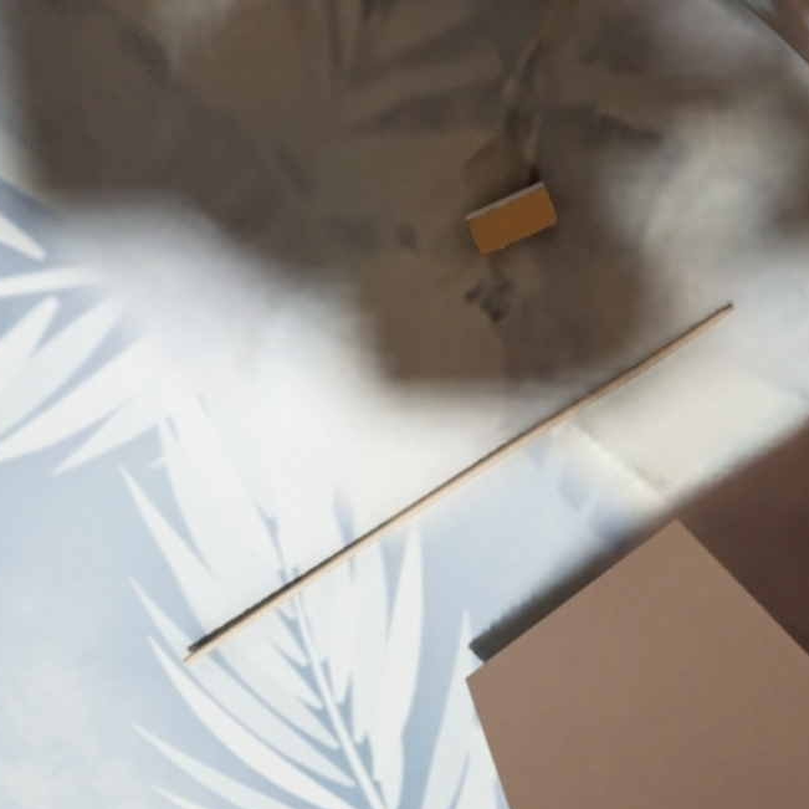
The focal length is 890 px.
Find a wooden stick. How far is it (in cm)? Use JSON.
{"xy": [415, 510], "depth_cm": 26.8}
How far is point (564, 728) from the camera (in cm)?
24.0
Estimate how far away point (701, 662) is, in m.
0.22
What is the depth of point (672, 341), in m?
0.24
